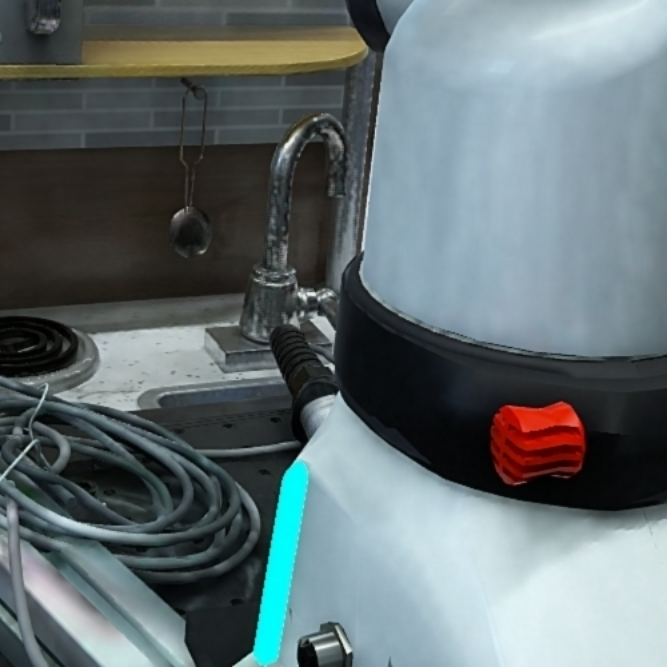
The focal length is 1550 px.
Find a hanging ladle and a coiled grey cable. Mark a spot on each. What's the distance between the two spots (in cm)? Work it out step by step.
Hanging ladle: at (183, 228), depth ≈ 126.6 cm
Coiled grey cable: at (94, 415), depth ≈ 68.6 cm
Offset in the image plane ≈ 10.1 cm
Depth offset = 126.6 - 68.6 = 58.0 cm
Total distance = sqrt(offset in the image plane^2 + depth offset^2) = sqrt(10.1^2 + 58.0^2) = 58.9 cm
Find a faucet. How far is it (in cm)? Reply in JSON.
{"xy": [326, 120], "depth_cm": 122.3}
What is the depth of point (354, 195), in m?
1.350
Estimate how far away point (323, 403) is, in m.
0.740
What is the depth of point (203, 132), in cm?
125.0
